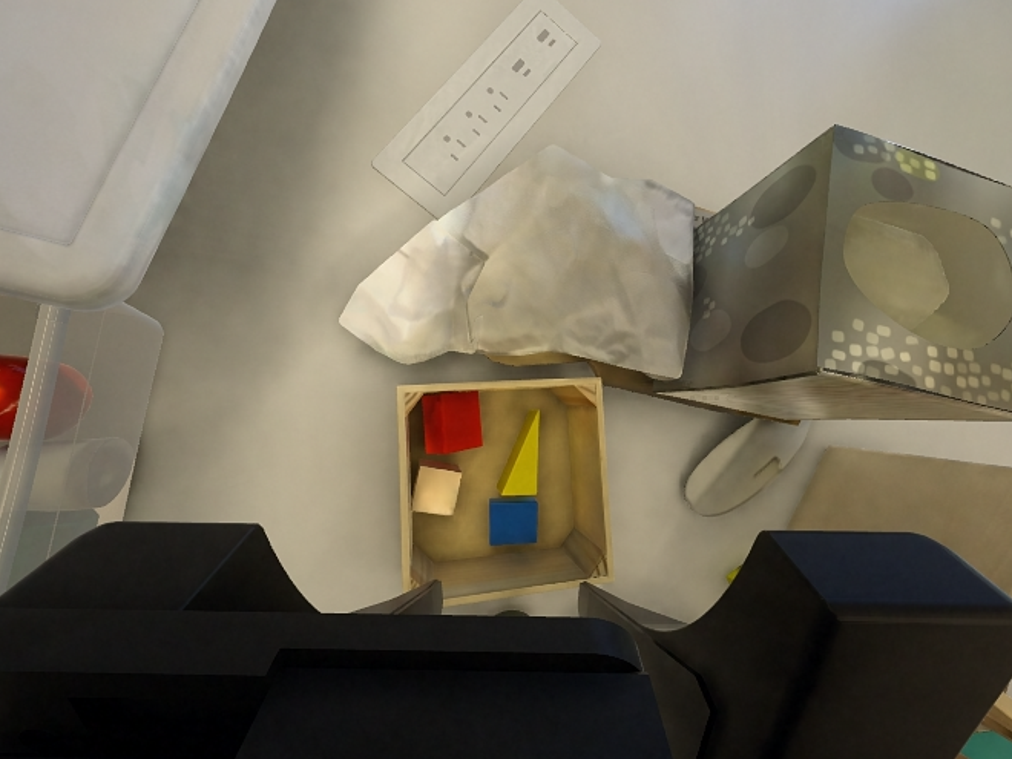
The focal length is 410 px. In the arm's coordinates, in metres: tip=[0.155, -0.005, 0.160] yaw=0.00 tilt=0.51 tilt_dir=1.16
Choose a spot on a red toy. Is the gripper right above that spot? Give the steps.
Red toy: at (448, 410)
Where the gripper would land: (463, 489)
Error right in the picture ≈ -0.015 m
Error up in the picture ≈ 0.059 m
Picture right, in the arm's axes = (cos(yaw), sin(yaw)) = (cos(0.00), sin(0.00)) = (1.000, 0.000)
Picture up, in the arm's axes = (-sin(yaw), cos(yaw)) = (0.000, 1.000)
Move = error right * picture right + error up * picture up = -0.015 * (1.000, 0.000) + 0.059 * (0.000, 1.000) = (-0.015, 0.059) m
Goal = tip + move = (0.155, -0.005) + (-0.015, 0.059) = (0.140, 0.054) m
Length of the move = sqrt((-0.015)^2 + 0.059^2) = 0.061 m
Lined up (within 0.02 m)? 0.061 >= 0.02, so no
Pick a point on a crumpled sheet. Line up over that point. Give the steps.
Crumpled sheet: at (546, 256)
Where the gripper would land: (463, 489)
Error right in the picture ≈ 0.045 m
Error up in the picture ≈ 0.160 m
Picture right, in the arm's axes = (cos(yaw), sin(yaw)) = (cos(0.00), sin(0.00)) = (1.000, 0.000)
Picture up, in the arm's axes = (-sin(yaw), cos(yaw)) = (0.000, 1.000)
Move = error right * picture right + error up * picture up = 0.045 * (1.000, 0.000) + 0.160 * (0.000, 1.000) = (0.045, 0.160) m
Goal = tip + move = (0.155, -0.005) + (0.045, 0.160) = (0.200, 0.155) m
Length of the move = sqrt(0.045^2 + 0.160^2) = 0.166 m
Lined up before moving (within 0.02 m)? 0.166 >= 0.02, so no
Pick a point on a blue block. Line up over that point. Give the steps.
Blue block: at (522, 525)
Where the gripper would land: (463, 489)
Error right in the picture ≈ 0.040 m
Error up in the picture ≈ -0.023 m
Picture right, in the arm's axes = (cos(yaw), sin(yaw)) = (cos(0.00), sin(0.00)) = (1.000, 0.000)
Picture up, in the arm's axes = (-sin(yaw), cos(yaw)) = (0.000, 1.000)
Move = error right * picture right + error up * picture up = 0.040 * (1.000, 0.000) + (-0.023) * (0.000, 1.000) = (0.040, -0.023) m
Goal = tip + move = (0.155, -0.005) + (0.040, -0.023) = (0.195, -0.028) m
Length of the move = sqrt(0.040^2 + (-0.023)^2) = 0.046 m
Lined up before moving (within 0.02 m)? 0.046 >= 0.02, so no
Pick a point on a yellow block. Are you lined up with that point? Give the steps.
Yellow block: at (515, 480)
Where the gripper would land: (463, 489)
Error right in the picture ≈ 0.033 m
Error up in the picture ≈ 0.010 m
Picture right, in the arm's axes = (cos(yaw), sin(yaw)) = (cos(0.00), sin(0.00)) = (1.000, 0.000)
Picture up, in the arm's axes = (-sin(yaw), cos(yaw)) = (0.000, 1.000)
Move = error right * picture right + error up * picture up = 0.033 * (1.000, 0.000) + 0.010 * (0.000, 1.000) = (0.033, 0.010) m
Goal = tip + move = (0.155, -0.005) + (0.033, 0.010) = (0.188, 0.005) m
Length of the move = sqrt(0.033^2 + 0.010^2) = 0.034 m
Lined up (within 0.02 m)? 0.034 >= 0.02, so no
